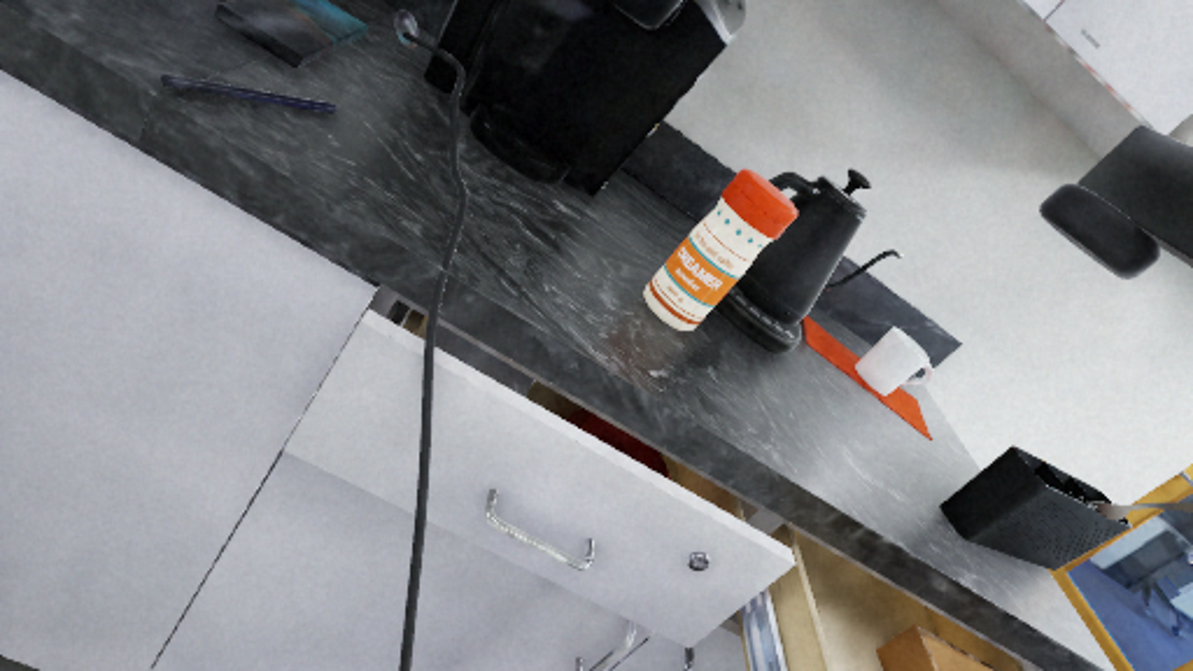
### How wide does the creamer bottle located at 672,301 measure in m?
0.069 metres

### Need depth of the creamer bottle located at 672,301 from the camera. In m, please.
0.717 metres

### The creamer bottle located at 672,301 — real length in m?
0.132 metres

